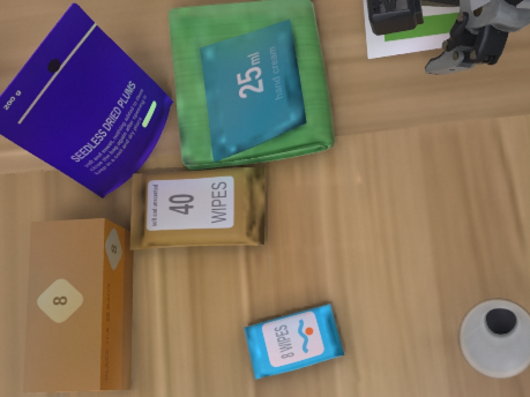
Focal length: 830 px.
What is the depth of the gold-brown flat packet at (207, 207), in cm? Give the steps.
Real size ~ 13.0 cm
Endpoints: (131, 210), (264, 205)
Size in pixels = sqrt((264 - 131)**2 + (210 - 205)**2) = 133 px
Distance from the camera = focal length * real size / size in pixels = 830 * 13.0 / 133 = 81.1 cm
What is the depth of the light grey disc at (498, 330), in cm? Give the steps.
Real size ~ 7.3 cm
Endpoints: (498, 297), (498, 378)
Size in pixels = 378 - 297 = 81 px
Distance from the camera = focal length * real size / size in pixels = 830 * 7.3 / 81 = 74.8 cm
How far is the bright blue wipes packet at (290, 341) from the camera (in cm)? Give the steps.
Real size ~ 8.4 cm
Endpoints: (249, 353), (336, 329)
Size in pixels = sqrt((336 - 249)**2 + (353 - 329)**2) = 90 px
Distance from the camera = focal length * real size / size in pixels = 830 * 8.4 / 90 = 77.5 cm
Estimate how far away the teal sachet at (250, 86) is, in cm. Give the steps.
Real size ~ 11.4 cm
Endpoints: (242, 34), (260, 144)
Size in pixels = sqrt((260 - 242)**2 + (144 - 34)**2) = 111 px
Distance from the camera = focal length * real size / size in pixels = 830 * 11.4 / 111 = 85.2 cm
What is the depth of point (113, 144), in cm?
78.7
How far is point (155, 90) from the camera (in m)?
0.812
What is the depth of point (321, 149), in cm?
81.3
